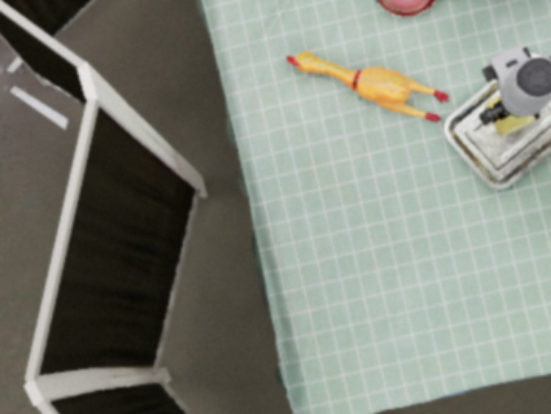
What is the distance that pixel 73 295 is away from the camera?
7.084ft

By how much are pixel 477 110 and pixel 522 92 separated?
15.80 inches

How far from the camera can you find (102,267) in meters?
2.352

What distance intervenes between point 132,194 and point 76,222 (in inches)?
16.60

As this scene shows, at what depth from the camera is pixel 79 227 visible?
2.105 m

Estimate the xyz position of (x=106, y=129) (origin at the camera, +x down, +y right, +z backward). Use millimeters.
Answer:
(-126, -275, -2150)

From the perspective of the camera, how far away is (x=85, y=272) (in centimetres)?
222.3

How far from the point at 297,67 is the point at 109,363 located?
71.5 centimetres

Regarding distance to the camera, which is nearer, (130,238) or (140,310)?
(130,238)

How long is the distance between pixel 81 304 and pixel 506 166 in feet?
3.198

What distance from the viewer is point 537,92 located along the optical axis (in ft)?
7.664

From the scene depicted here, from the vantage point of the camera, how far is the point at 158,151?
2.640 meters

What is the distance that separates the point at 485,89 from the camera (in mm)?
2737

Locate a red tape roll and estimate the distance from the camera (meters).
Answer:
(396, 0), 2.732 meters

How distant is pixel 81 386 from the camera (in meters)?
2.260

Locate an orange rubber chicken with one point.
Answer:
[384, 92]

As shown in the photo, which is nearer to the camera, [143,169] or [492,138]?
[143,169]

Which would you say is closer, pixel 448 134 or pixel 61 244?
pixel 61 244

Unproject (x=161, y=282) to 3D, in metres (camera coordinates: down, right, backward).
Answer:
(0.176, -0.264, -3.075)
